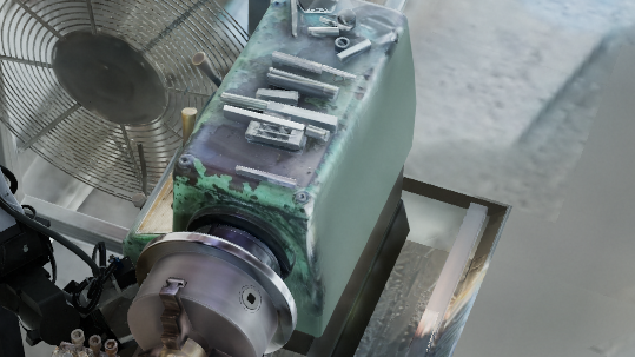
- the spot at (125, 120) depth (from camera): 2.99 meters.
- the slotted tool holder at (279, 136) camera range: 2.04 meters.
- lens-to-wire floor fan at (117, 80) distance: 2.92 meters.
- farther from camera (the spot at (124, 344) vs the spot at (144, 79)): The spot at (144, 79).
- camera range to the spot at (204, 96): 2.87 meters.
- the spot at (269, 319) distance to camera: 1.98 meters.
